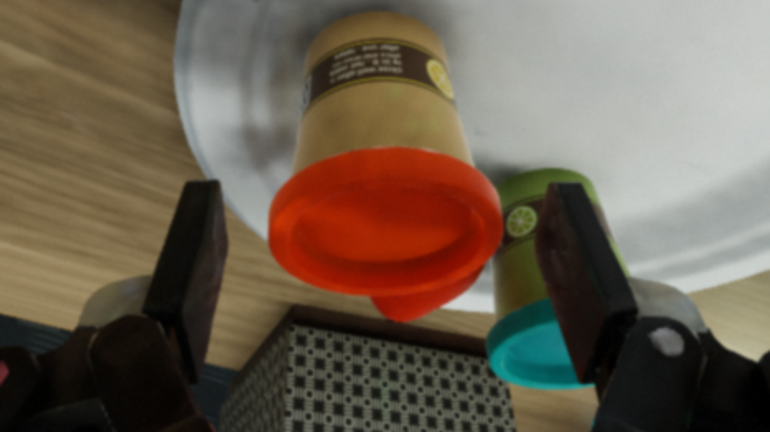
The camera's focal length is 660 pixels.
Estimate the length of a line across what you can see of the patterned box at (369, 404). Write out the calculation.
Physical span ≈ 14.5 cm
Endpoints: (222, 403), (512, 406)
Span in pixels = √((512 − 222)² + (406 − 403)²) = 290 px
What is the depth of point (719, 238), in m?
0.224
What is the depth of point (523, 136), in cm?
20.1
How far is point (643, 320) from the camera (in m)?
0.109
